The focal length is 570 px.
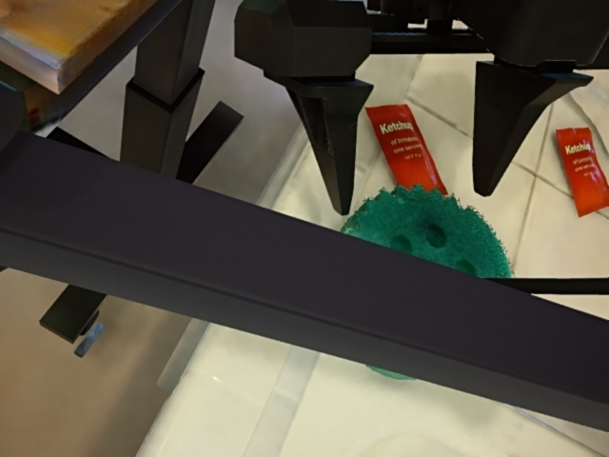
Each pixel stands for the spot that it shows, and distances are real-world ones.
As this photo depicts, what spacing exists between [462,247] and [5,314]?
104.5 cm

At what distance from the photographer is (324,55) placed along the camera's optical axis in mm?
218

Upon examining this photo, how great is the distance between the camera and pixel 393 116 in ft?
1.246

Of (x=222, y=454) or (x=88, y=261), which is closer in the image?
(x=88, y=261)

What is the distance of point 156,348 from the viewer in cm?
116.3

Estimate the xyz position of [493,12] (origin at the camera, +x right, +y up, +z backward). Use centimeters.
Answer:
(6.8, 7.7, -20.3)

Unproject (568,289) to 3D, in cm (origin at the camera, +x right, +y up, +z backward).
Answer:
(6.5, -1.5, -13.9)

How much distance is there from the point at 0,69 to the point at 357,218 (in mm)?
278

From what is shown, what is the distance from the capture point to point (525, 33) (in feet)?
0.643

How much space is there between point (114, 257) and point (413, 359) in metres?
0.071

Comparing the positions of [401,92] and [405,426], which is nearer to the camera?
[405,426]

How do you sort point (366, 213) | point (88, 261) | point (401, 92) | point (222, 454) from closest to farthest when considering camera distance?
point (88, 261)
point (222, 454)
point (366, 213)
point (401, 92)

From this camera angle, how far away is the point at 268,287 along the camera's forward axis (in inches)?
4.71

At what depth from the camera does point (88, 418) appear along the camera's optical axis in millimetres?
1075

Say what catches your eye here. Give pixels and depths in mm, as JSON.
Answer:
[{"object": "red ketchup packet", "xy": [574, 146], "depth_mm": 421}]

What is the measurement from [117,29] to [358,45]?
0.268m

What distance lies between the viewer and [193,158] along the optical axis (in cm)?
125.2

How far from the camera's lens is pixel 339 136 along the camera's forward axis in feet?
0.836
